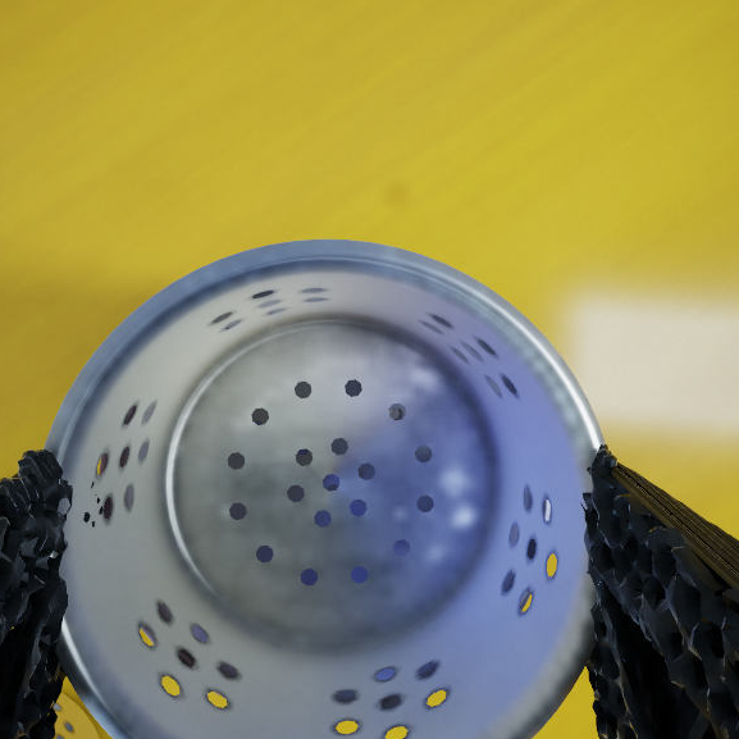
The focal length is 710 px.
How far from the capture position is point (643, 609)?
3.00 inches

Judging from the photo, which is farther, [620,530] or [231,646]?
[231,646]

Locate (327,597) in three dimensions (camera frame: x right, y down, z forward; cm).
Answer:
(-0.7, 4.0, 12.6)

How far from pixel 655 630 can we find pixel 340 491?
62 millimetres

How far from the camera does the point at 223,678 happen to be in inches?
4.29

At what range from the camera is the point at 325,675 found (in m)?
0.12

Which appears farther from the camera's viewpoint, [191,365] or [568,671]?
[191,365]

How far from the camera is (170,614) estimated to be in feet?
0.37

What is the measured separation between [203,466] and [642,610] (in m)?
0.07

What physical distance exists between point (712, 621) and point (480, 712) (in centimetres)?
4.4

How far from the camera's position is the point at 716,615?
0.06m

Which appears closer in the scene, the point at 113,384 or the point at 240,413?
the point at 113,384

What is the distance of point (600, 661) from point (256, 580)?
6.0 cm

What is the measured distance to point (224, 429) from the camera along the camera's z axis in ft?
0.41

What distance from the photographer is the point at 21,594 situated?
77mm

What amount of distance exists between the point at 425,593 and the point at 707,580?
0.222 feet

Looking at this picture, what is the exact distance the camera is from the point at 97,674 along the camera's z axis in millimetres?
89

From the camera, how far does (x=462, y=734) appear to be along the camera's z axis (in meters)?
0.10

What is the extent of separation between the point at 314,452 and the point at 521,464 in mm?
36

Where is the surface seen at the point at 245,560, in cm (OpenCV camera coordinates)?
(-2.2, 3.3, 12.5)

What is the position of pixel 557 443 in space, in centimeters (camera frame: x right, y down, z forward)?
(2.6, 1.0, 9.7)
